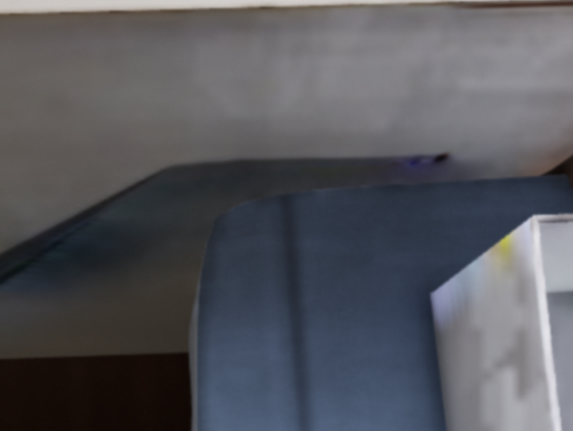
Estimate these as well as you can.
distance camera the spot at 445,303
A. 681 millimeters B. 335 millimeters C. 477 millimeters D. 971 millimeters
B.
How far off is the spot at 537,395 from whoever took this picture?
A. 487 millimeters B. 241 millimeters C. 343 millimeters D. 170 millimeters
B.
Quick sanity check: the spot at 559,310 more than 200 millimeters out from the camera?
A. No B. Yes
B.
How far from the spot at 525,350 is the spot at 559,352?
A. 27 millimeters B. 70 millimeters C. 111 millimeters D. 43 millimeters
C.
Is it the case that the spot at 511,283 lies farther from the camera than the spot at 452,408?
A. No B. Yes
A.
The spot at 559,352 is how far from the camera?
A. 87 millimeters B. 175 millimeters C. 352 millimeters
C.
